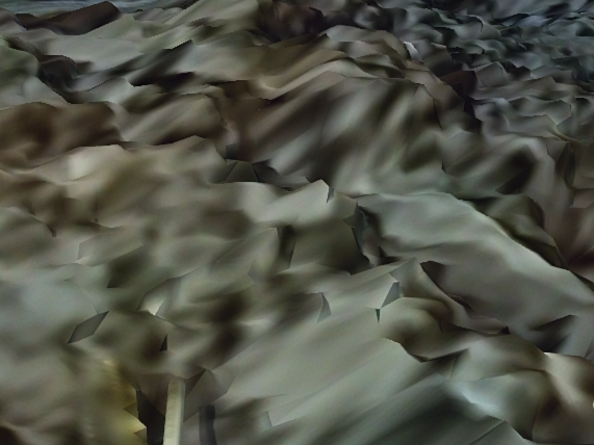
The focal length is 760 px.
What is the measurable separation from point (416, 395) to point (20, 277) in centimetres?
13.2

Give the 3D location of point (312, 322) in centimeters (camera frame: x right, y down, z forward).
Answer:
(0.4, 3.0, 22.8)

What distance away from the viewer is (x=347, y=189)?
0.974ft

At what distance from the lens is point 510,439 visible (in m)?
0.174

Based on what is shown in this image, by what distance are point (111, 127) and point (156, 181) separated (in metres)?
0.046

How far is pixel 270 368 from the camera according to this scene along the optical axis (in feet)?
0.740

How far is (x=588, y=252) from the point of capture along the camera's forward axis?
0.988 feet

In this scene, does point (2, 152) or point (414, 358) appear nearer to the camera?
point (414, 358)

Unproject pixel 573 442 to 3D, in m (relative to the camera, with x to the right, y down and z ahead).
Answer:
(0.065, 0.052, 0.188)

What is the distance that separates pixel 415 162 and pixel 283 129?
0.053m

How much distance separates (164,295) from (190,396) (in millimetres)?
36

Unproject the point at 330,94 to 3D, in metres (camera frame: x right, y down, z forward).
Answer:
(0.013, -0.050, 0.296)

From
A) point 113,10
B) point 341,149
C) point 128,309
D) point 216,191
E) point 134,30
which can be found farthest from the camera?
point 113,10

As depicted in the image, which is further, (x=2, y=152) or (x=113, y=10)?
(x=113, y=10)

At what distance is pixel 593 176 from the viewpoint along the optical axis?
1.028 feet

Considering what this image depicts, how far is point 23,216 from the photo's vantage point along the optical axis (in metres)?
0.257

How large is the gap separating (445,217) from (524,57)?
0.543ft

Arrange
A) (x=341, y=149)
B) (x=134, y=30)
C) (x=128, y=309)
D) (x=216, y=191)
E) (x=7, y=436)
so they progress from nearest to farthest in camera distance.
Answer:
(x=7, y=436)
(x=128, y=309)
(x=216, y=191)
(x=341, y=149)
(x=134, y=30)

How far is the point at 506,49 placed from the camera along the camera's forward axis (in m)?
0.409

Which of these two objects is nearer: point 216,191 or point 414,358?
point 414,358

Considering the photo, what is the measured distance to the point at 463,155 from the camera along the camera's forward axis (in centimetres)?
30.6

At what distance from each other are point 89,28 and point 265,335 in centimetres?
26.0

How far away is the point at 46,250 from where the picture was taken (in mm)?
251
